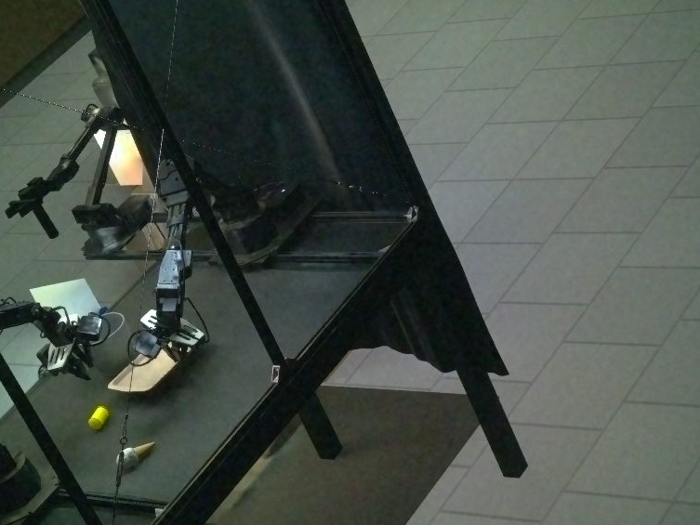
A string stretched from point (297, 338) to point (298, 269) would measure 0.32 meters.
Straight-line distance, point (202, 151) to point (65, 160): 0.35 meters.
Seen from the camera, point (202, 151) lies at a depth of 5.02 meters.
